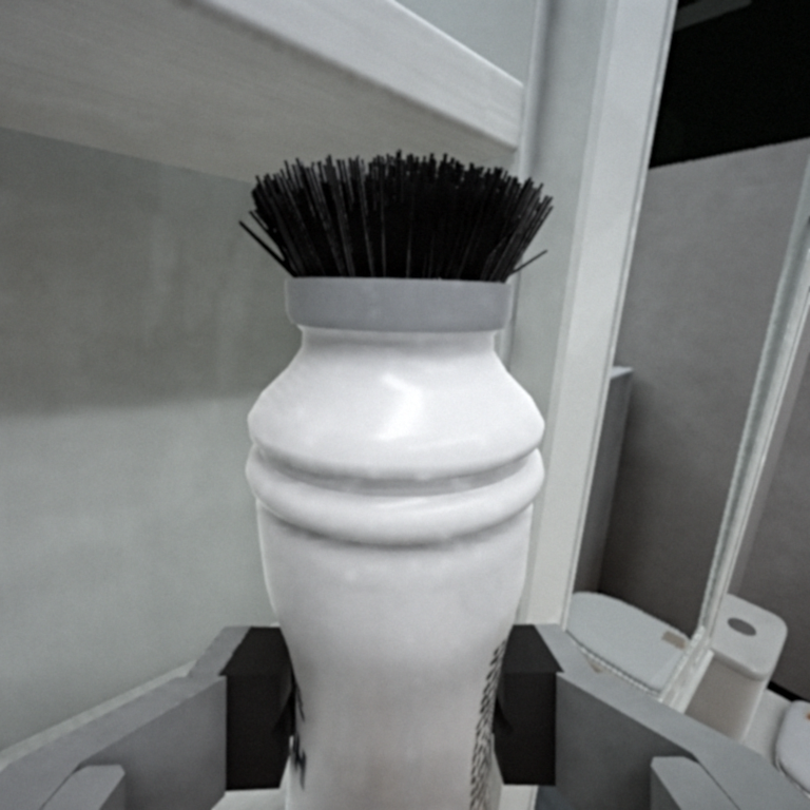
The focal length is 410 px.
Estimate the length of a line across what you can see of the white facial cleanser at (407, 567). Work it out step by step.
True size ≈ 3.2 cm
Endpoints: (263, 567), (526, 567)
Size in the image = 526 - 263 = 263 px
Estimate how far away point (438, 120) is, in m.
0.09
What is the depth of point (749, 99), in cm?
19.4
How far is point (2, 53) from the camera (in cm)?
7.5
